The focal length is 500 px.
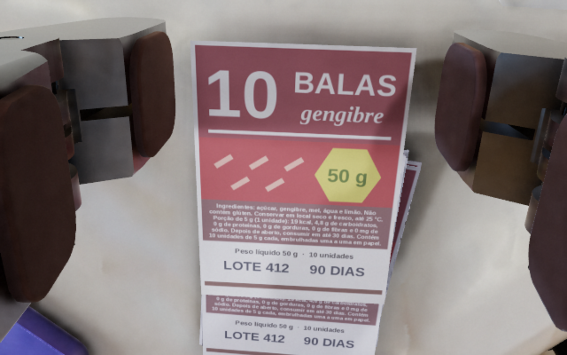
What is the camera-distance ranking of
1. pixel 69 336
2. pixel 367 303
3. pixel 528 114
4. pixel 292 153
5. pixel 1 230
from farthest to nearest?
pixel 69 336, pixel 367 303, pixel 292 153, pixel 528 114, pixel 1 230

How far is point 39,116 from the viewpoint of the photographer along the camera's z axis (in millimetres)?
73

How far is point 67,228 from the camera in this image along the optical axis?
84 mm

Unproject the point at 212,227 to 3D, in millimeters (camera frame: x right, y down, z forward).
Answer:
(-25, 17, 175)

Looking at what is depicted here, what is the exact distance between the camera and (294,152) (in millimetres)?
162

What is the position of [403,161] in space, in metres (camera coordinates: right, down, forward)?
(0.039, -0.005, 0.164)

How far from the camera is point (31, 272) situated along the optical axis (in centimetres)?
7.0

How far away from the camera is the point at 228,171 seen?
16.6cm

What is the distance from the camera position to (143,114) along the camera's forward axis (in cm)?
12.0

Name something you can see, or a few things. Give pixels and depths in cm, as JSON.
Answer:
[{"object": "red label card", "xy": [260, 109], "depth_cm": 15.7}]

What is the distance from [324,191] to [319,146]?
0.051 feet

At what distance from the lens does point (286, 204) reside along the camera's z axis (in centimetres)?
17.0

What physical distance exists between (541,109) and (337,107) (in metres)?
0.06

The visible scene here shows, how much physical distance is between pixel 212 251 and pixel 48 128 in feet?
0.36

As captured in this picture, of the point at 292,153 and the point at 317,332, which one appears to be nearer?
the point at 292,153

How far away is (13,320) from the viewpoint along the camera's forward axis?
2.78 inches

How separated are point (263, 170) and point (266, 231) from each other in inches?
0.88

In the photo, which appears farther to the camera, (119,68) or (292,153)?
(292,153)
